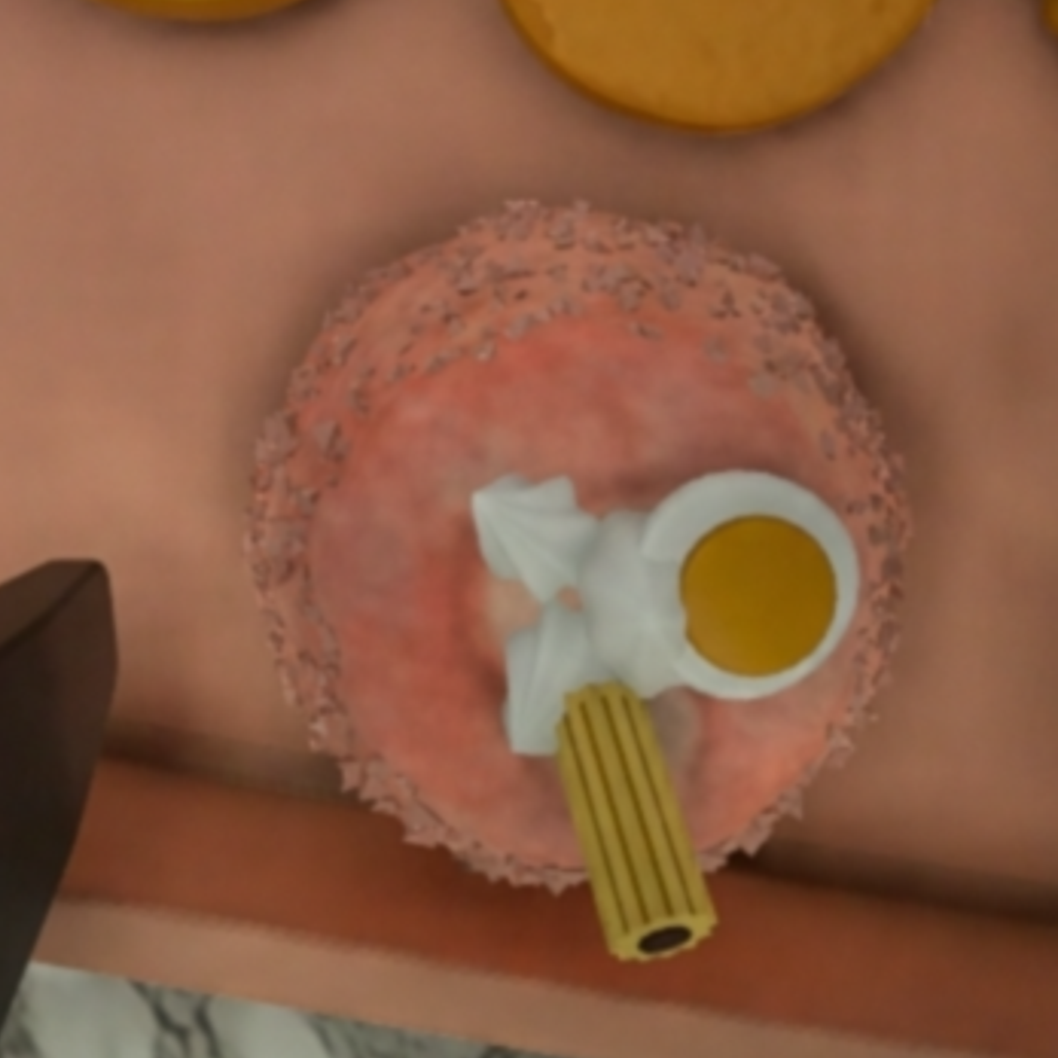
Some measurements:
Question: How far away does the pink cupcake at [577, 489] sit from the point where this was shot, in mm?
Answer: About 99 mm

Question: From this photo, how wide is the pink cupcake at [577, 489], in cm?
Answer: About 5.2 cm

